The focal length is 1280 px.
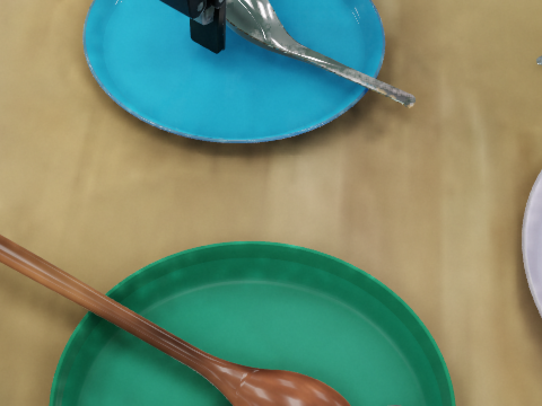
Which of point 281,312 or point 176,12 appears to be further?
point 176,12

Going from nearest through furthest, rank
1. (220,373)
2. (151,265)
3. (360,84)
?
(220,373)
(151,265)
(360,84)

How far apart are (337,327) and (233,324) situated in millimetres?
52

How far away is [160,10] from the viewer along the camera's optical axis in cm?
77.7

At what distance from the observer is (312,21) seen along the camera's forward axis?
77.5 centimetres

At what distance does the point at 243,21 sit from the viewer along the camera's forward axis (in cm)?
76.2

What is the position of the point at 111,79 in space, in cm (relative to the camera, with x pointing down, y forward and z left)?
(-7.1, 73.6, 9.2)

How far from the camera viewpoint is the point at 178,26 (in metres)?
0.768

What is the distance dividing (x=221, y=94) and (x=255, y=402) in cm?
21.5

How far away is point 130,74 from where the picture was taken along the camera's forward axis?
2.426 ft

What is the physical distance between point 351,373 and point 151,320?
0.335 ft

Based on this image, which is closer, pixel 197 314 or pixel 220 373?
pixel 220 373

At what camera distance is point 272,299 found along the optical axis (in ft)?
2.109

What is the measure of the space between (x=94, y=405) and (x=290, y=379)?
0.094 metres

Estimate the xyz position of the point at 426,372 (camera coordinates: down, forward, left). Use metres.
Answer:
(0.081, 0.609, -0.074)

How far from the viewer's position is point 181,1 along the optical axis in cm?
68.4

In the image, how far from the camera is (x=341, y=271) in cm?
63.6
